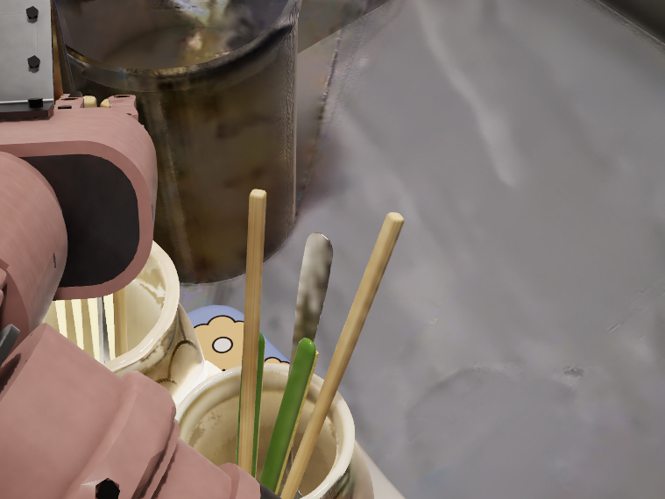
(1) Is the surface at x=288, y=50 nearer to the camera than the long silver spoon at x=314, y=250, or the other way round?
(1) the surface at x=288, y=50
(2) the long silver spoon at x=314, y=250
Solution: 2
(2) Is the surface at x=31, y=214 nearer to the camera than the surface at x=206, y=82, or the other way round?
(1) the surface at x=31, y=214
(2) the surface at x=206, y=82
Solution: 1
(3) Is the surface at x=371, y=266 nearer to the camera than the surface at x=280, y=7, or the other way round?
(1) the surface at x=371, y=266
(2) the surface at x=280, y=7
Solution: 1
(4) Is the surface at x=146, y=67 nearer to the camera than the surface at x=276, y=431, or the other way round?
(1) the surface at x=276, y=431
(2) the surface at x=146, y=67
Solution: 1
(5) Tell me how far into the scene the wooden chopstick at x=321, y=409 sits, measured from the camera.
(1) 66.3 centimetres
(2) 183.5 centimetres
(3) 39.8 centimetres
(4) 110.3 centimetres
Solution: 1
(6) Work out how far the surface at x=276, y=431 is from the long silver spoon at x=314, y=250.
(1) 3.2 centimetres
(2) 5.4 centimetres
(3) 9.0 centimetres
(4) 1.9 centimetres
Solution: 3
